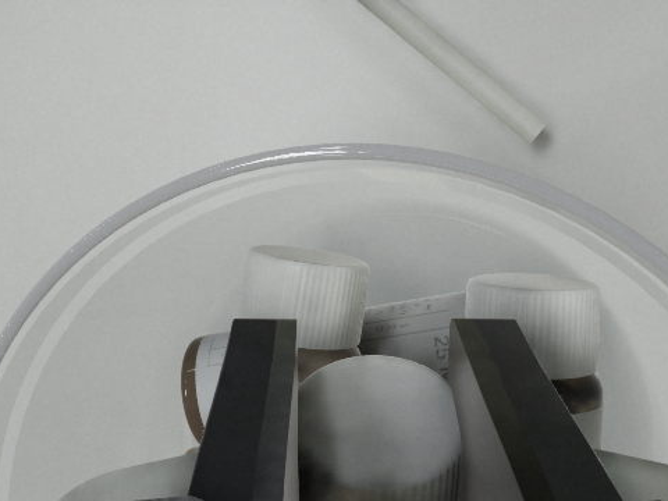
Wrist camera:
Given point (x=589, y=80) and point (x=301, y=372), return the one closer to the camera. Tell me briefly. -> Going with point (x=301, y=372).
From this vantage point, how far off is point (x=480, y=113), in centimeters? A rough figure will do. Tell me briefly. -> It's roughly 17 centimetres from the lens.
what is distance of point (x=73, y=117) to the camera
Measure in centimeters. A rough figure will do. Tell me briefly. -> Its depth is about 18 centimetres.
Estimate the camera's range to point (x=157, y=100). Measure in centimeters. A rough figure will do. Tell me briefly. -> Roughly 18 centimetres from the viewpoint.
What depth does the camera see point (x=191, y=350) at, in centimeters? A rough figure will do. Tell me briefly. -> The camera is 16 centimetres from point (x=191, y=350).
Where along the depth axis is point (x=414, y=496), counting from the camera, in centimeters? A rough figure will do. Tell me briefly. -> It's 8 centimetres away.
